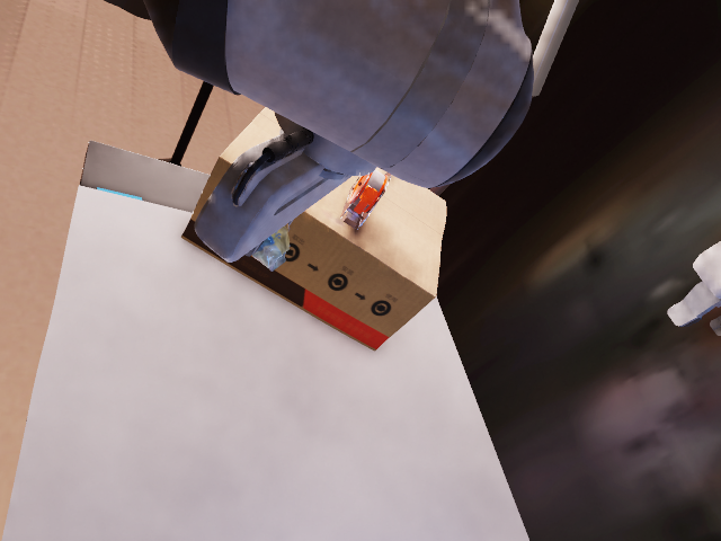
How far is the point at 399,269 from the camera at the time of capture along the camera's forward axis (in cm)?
56.4

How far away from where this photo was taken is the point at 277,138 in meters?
0.33

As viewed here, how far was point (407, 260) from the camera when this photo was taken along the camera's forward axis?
58.5 cm

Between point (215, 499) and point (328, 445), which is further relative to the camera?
point (328, 445)

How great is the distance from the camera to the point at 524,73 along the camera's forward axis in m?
0.22

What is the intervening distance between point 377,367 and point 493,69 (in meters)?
0.47

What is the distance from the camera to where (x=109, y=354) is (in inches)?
17.96

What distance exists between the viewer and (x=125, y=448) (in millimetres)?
415

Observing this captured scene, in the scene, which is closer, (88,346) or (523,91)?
(523,91)

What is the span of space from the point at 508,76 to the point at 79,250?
1.496ft

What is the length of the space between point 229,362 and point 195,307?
0.07 m

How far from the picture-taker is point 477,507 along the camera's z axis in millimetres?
580

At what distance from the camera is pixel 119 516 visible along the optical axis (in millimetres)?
383

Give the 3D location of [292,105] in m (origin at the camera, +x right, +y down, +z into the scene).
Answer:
(-0.030, -0.072, 0.217)

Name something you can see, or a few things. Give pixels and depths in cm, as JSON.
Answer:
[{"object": "tape measure", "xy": [364, 197], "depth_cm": 54.8}]

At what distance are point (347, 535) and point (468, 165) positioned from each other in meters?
0.39

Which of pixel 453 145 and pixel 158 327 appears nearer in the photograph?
pixel 453 145

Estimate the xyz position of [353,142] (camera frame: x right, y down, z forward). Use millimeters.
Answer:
(-3, -60, 234)
